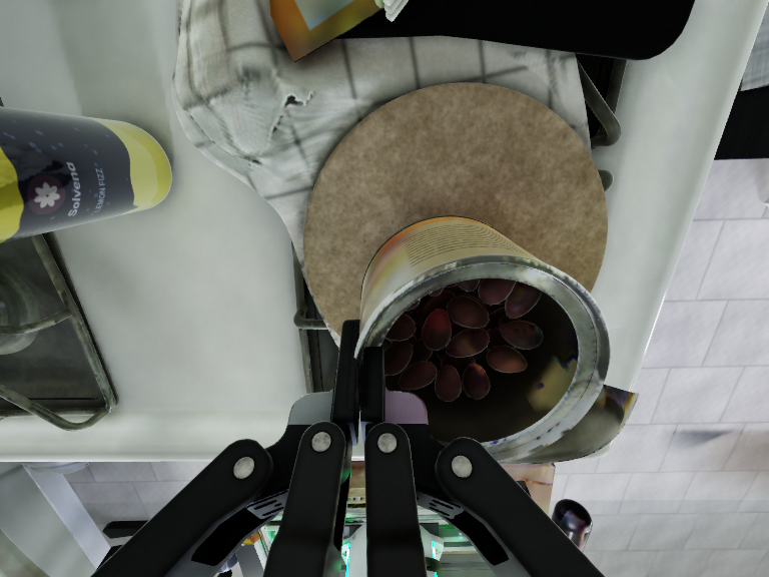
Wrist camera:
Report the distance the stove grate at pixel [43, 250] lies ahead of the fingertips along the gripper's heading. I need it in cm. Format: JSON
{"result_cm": 11.6}
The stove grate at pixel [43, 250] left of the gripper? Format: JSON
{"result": true}
